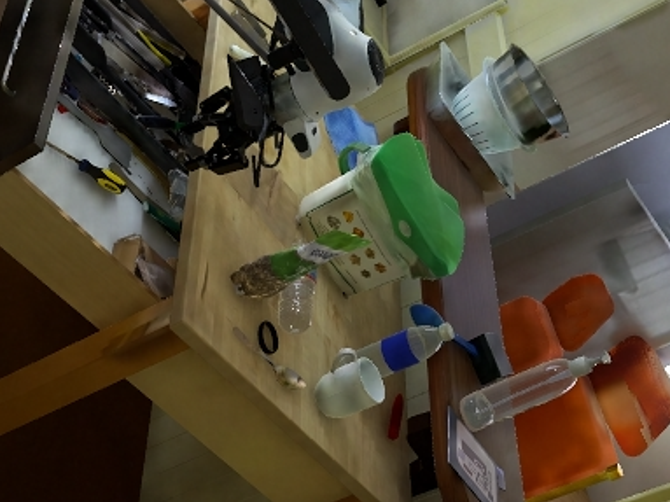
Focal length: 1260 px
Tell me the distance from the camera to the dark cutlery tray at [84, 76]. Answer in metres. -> ~2.21 m
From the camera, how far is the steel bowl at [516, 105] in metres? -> ~2.73 m
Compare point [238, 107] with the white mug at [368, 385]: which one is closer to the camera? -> Point [238, 107]
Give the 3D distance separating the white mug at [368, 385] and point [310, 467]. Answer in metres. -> ~0.18 m
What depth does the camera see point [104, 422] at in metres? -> ~2.67 m
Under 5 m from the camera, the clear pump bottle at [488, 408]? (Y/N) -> Y
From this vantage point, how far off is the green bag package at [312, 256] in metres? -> ~1.98 m
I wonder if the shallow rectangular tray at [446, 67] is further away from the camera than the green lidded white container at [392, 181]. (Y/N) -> Y
